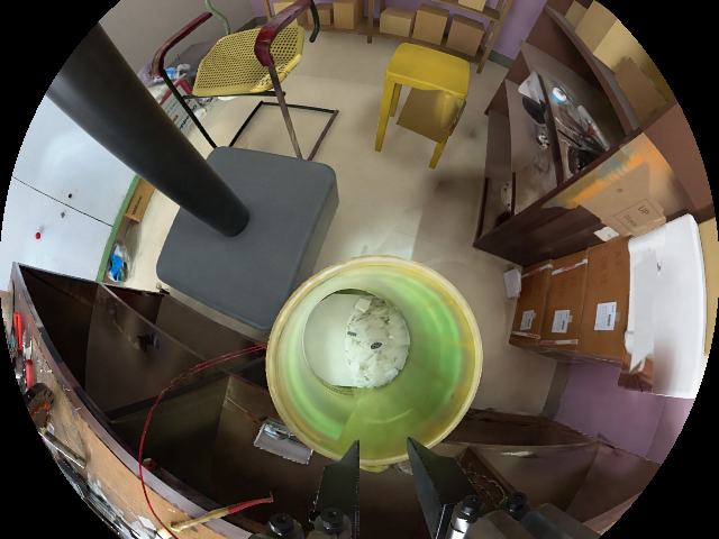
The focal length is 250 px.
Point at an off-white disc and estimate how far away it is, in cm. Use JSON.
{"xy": [326, 354], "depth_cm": 53.2}
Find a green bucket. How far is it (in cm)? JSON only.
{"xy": [453, 377], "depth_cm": 32.8}
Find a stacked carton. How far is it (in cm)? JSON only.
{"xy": [569, 303], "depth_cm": 62.0}
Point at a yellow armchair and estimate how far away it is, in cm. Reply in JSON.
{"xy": [257, 66], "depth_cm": 58.7}
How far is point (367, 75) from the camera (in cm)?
121.9
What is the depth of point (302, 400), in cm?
34.0
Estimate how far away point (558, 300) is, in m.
0.679
